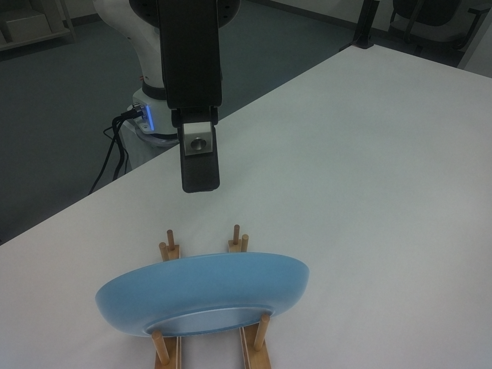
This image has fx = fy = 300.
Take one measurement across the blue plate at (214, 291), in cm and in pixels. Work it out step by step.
True size: about 17.3 cm
Edge pixels: (98, 309), (309, 279)
Size in the image = sqrt((309 - 98)^2 + (309 - 279)^2) = 213 px
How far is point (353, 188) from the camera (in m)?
0.61
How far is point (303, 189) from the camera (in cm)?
60.2
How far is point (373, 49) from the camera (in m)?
1.17
